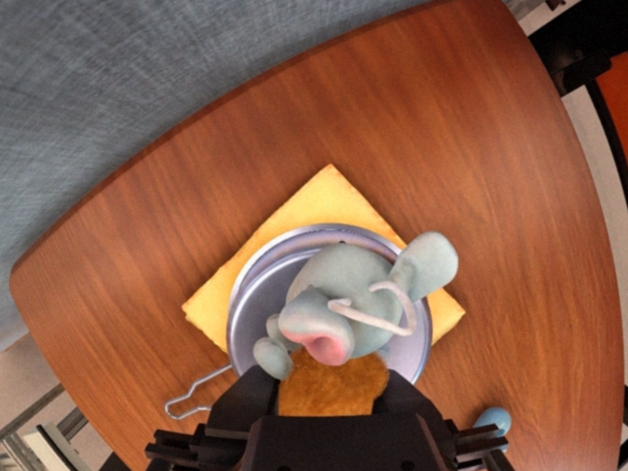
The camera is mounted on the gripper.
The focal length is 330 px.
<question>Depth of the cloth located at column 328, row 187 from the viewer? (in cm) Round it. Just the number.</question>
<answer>15</answer>
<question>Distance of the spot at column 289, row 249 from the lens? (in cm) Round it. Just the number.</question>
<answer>13</answer>
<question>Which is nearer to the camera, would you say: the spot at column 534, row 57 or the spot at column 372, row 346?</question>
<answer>spot at column 372, row 346</answer>
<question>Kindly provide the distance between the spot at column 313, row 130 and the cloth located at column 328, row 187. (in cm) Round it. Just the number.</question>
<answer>3</answer>
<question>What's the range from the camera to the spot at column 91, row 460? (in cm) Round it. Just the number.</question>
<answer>91</answer>
